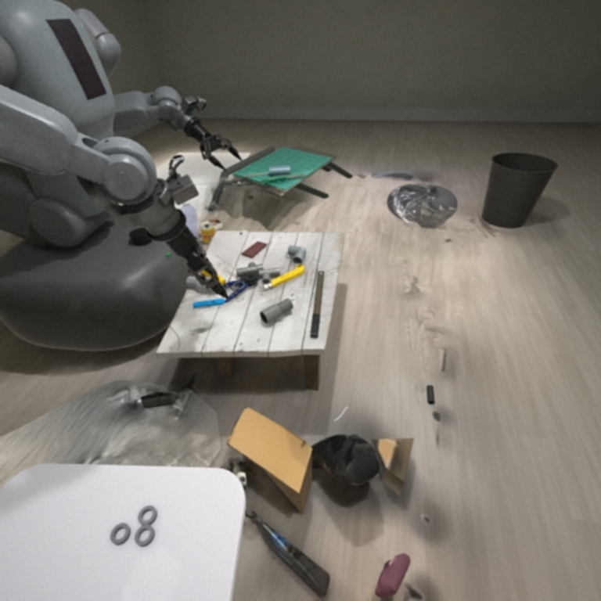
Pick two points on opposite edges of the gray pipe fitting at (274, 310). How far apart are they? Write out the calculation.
Real size ≈ 8.2 cm
Edge pixels: (261, 318), (291, 302)
Apparent size = √((291 - 261)² + (318 - 302)²) = 34 px
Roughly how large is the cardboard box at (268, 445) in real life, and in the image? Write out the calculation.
Real size ≈ 20.3 cm
Edge pixels: (238, 417), (311, 484)
Apparent size = √((311 - 238)² + (484 - 417)²) = 99 px
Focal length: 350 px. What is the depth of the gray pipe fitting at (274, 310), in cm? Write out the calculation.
Distance from the camera = focal length · real size / apparent size = 350 · 8.2 / 34 = 84.4 cm
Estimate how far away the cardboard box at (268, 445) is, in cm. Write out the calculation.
Distance from the camera = focal length · real size / apparent size = 350 · 20.3 / 99 = 71.8 cm
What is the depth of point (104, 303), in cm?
92.7
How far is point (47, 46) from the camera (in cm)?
71.7
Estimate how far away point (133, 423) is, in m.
0.835
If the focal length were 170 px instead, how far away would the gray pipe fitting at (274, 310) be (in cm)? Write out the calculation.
Distance from the camera = focal length · real size / apparent size = 170 · 8.2 / 34 = 41.0 cm
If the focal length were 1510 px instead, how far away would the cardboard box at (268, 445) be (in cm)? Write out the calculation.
Distance from the camera = focal length · real size / apparent size = 1510 · 20.3 / 99 = 309.6 cm
